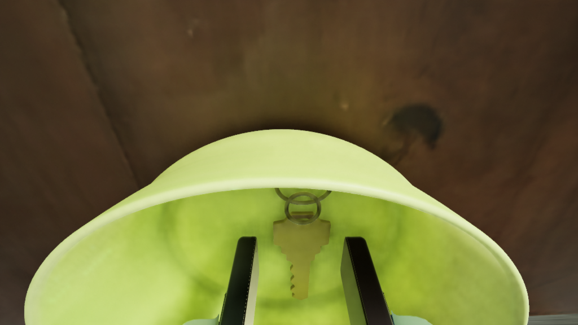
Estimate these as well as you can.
Judging by eye, the spot at pixel [339, 192] is 9.9 centimeters from the camera.
From the viewpoint, the key @ [314, 236] is farther than the spot at pixel [175, 116] by approximately 2.1 centimeters.
The spot at pixel [18, 176] is at a depth of 9.7 centimeters.
Along the camera's viewing axis, the spot at pixel [328, 276] is 12.4 centimeters out.
The image puts the spot at pixel [326, 99] at a depth of 8.4 centimeters.
Measured from the camera, the spot at pixel [320, 200] is 9.8 centimeters away.
The spot at pixel [108, 205] has a depth from the camera of 10.5 centimeters.
